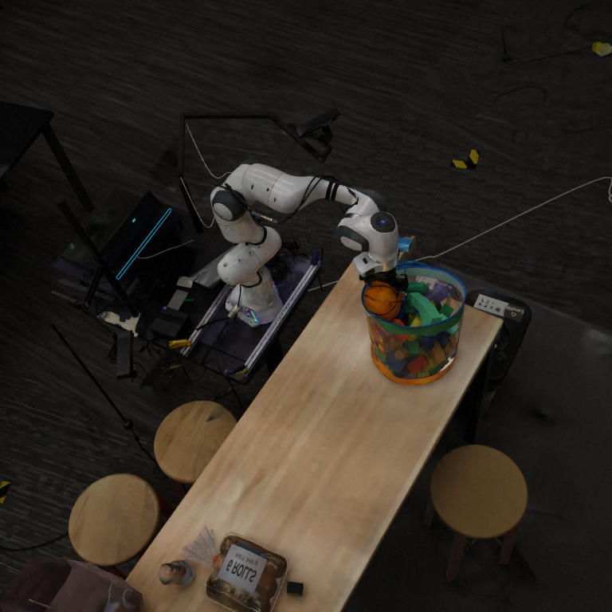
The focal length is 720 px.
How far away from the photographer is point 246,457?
2.31m

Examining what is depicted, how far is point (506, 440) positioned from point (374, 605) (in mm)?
934

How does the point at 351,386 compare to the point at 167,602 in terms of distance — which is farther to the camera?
the point at 351,386

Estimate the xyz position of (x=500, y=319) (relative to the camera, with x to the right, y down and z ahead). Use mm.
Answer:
(670, 48, 2480)

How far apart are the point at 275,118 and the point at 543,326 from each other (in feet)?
5.57

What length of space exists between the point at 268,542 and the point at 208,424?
68.7 cm

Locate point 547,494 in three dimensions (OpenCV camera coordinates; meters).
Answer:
(1.040, 0.813, 3.096)

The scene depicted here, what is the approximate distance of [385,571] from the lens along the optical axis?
2996mm

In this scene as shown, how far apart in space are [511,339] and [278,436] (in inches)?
45.42

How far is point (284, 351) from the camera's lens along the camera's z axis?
11.934ft

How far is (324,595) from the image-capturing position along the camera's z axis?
2045 mm

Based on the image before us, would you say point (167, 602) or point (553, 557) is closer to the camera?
point (167, 602)

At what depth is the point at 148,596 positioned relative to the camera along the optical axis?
6.899 ft

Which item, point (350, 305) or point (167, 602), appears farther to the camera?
point (350, 305)

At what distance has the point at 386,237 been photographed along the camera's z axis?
196.4 centimetres

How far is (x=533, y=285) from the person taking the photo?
3.69 metres

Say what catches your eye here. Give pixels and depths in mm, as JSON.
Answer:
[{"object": "stool", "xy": [492, 494], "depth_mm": 2467}]

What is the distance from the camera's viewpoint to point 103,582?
1879mm
